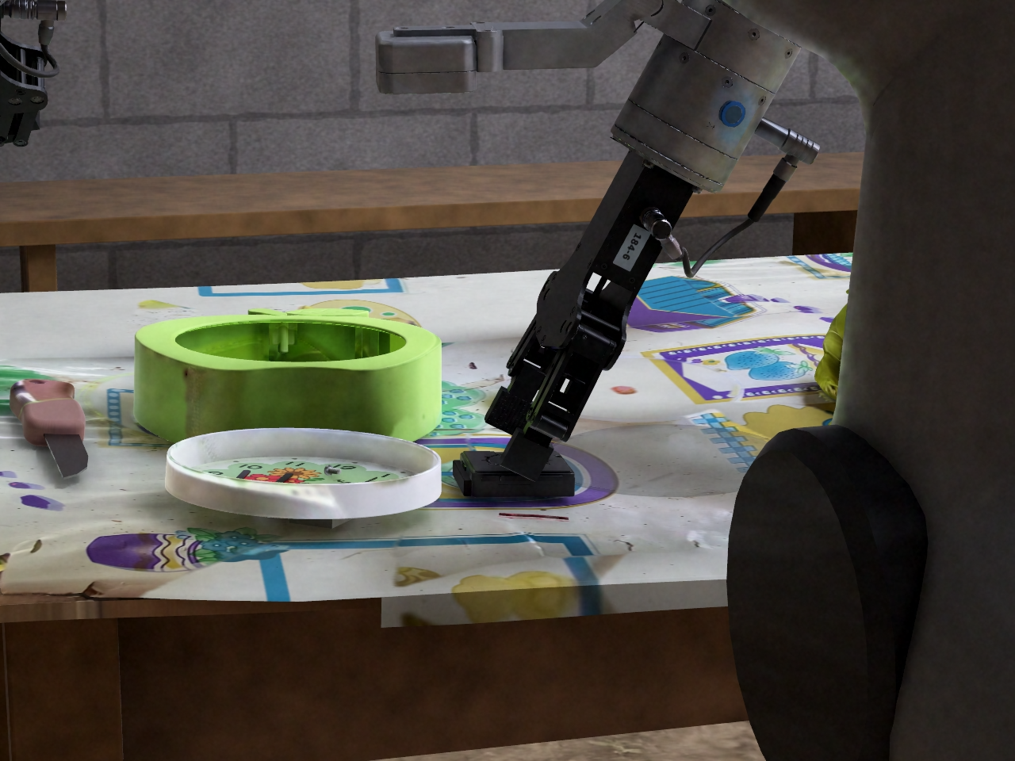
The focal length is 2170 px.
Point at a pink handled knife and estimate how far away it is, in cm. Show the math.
Location: (45, 405)
Endpoints: (24, 437), (84, 414)
Size in the image = √((84 - 24)² + (437 - 414)²) = 64 px
Physical size ≈ 3.2 cm
Distance from the camera = focal length · physical size / size in the image = 2170 · 3.2 / 64 = 108.5 cm
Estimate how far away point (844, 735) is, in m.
0.539
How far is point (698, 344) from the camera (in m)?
1.279
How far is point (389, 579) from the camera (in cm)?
85.4
